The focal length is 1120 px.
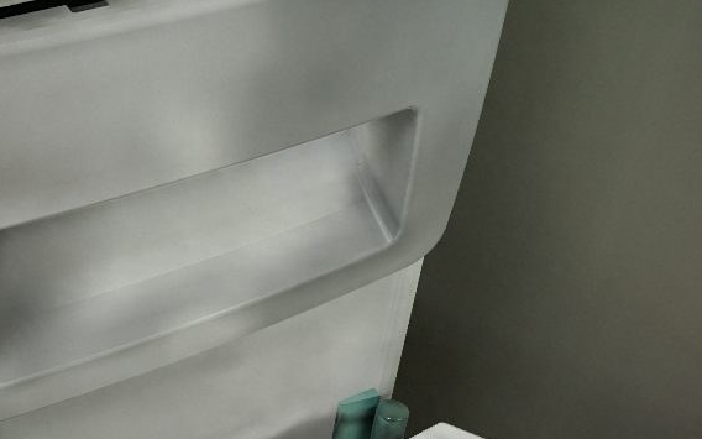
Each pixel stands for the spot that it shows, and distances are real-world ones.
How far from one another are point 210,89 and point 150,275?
59 mm

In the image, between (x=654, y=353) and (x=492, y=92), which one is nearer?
(x=654, y=353)

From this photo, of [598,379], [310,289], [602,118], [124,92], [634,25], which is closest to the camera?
[124,92]

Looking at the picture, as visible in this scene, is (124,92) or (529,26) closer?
(124,92)

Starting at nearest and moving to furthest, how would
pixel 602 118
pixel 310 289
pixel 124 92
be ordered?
pixel 124 92, pixel 310 289, pixel 602 118

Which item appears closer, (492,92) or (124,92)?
(124,92)

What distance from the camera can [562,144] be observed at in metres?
0.496

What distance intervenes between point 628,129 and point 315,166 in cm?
23.1

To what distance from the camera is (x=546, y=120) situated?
500 mm

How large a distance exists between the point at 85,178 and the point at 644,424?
0.372 m

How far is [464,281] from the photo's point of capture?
59.8 cm

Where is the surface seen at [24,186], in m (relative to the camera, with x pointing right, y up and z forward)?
(-0.056, 0.006, 0.190)

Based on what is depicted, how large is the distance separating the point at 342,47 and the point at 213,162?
32 mm

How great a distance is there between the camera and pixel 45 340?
23.0 cm

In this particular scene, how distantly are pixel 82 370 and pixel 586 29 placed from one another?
11.65 inches

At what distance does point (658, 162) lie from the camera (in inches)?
17.70

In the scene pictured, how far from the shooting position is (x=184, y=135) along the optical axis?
20.2 centimetres

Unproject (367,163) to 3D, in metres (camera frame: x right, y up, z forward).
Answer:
(0.004, 0.013, 0.266)

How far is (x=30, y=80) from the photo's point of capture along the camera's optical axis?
0.583 feet

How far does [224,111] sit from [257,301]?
0.195ft

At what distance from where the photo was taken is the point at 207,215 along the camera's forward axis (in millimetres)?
250

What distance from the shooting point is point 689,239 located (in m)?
0.448

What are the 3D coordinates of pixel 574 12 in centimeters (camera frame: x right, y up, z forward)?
(9.2, 8.5, 46.5)
